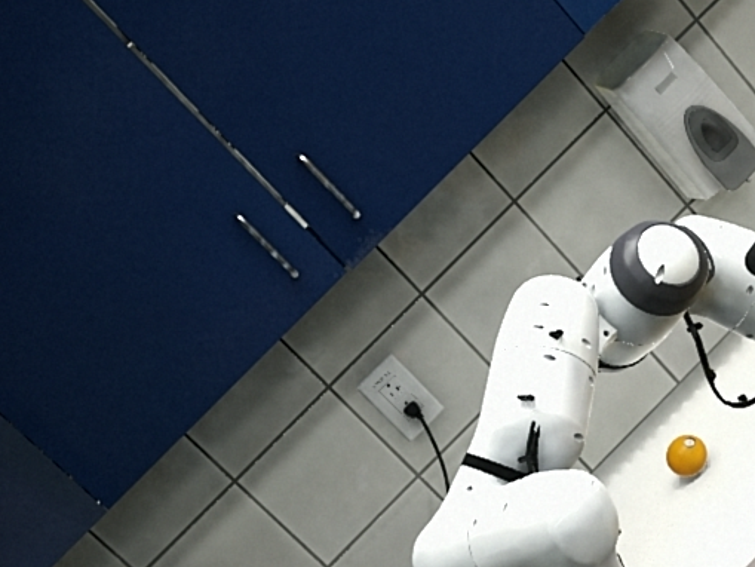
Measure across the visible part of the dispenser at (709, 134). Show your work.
True span: about 14.7 cm
Edges: (686, 108), (750, 180)
Span in pixels = sqrt((750 - 686)^2 + (180 - 108)^2) = 96 px
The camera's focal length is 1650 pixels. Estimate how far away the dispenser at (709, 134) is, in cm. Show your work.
Distance from the camera = focal length * true span / span in pixels = 1650 * 14.7 / 96 = 252.7 cm
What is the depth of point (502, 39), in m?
2.129
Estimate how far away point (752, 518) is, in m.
2.159
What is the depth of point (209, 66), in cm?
203.6
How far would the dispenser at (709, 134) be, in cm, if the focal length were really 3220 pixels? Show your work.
Distance from the camera = focal length * true span / span in pixels = 3220 * 14.7 / 96 = 493.1 cm
